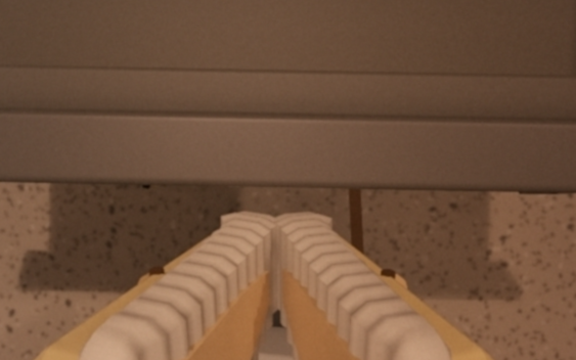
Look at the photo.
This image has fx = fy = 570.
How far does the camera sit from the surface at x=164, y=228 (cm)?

The camera is 93.6 centimeters from the surface at x=164, y=228.

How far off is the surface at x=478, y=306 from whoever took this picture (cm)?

It's 93.7 centimeters away.

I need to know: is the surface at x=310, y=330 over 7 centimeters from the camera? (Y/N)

Y

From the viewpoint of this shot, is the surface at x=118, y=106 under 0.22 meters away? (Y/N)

Y

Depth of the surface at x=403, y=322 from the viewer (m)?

Close to 0.088 meters.

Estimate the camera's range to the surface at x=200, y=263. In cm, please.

Looks like 11.6 centimeters.

